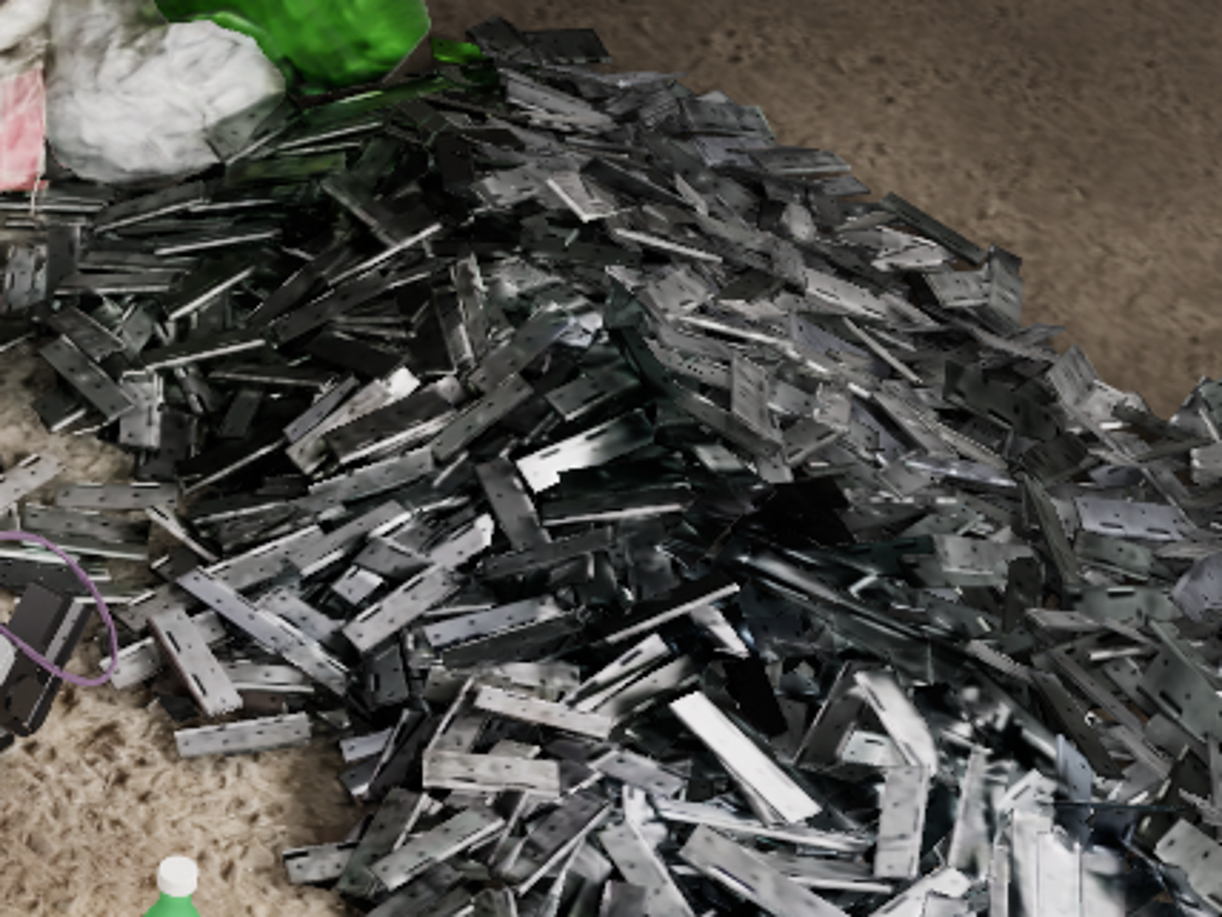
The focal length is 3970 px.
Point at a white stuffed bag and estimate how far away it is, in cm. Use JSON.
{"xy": [121, 72], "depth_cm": 413.5}
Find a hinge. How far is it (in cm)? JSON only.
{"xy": [404, 909], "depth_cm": 341.6}
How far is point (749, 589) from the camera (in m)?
3.69
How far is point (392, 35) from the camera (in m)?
4.28
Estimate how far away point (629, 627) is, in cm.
361.3
